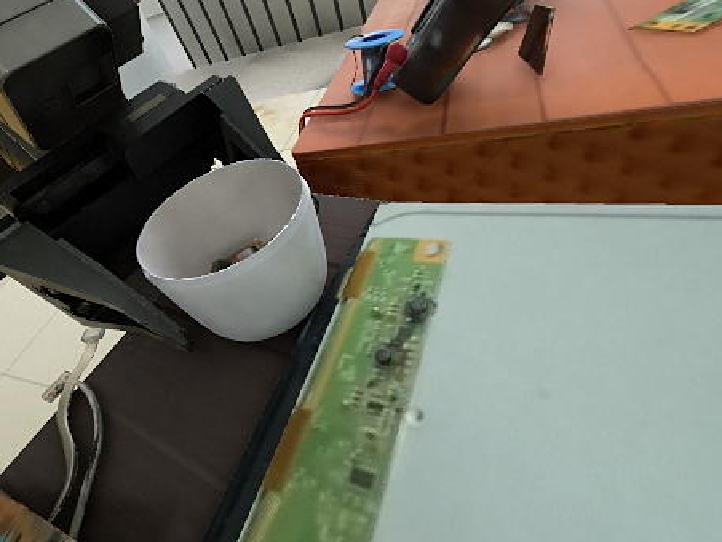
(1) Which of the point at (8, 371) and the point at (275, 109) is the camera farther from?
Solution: The point at (275, 109).
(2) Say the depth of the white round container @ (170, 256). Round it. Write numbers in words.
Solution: Seven inches.
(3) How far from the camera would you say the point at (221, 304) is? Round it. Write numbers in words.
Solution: Five inches.
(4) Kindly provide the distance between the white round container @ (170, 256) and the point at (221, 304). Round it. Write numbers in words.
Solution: Two inches.
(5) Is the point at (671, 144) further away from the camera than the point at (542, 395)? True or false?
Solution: True.
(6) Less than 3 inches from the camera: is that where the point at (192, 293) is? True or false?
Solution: False.
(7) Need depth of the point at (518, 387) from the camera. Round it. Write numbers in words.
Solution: Five inches.
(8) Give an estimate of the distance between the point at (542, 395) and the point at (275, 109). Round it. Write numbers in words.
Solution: Fifty-four inches.
